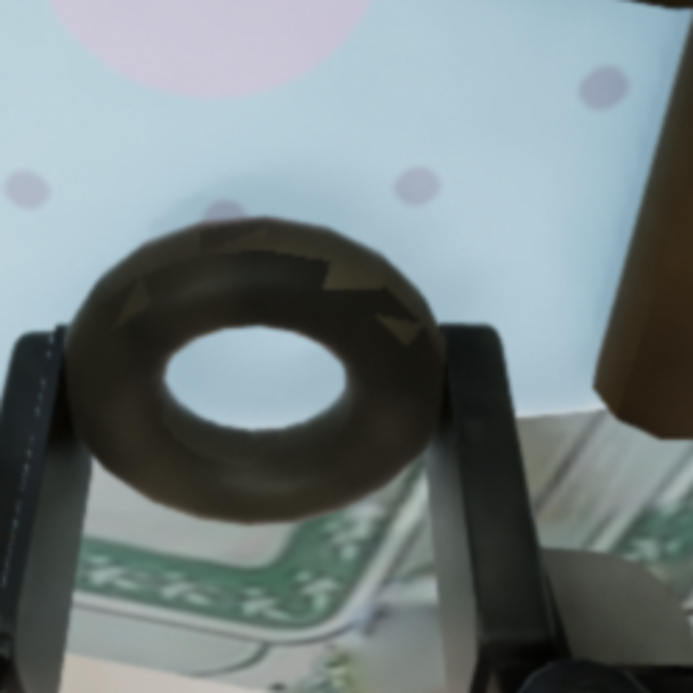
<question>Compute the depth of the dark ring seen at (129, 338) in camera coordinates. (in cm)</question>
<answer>~10.6 cm.</answer>
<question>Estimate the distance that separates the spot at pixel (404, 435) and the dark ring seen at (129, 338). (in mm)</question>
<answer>~30 mm.</answer>
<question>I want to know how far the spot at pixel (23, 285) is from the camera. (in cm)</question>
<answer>~13.9 cm.</answer>
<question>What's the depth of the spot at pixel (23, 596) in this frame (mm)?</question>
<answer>~95 mm.</answer>
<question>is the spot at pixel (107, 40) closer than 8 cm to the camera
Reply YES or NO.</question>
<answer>NO.</answer>
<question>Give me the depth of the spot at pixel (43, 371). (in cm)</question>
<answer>~11.0 cm.</answer>
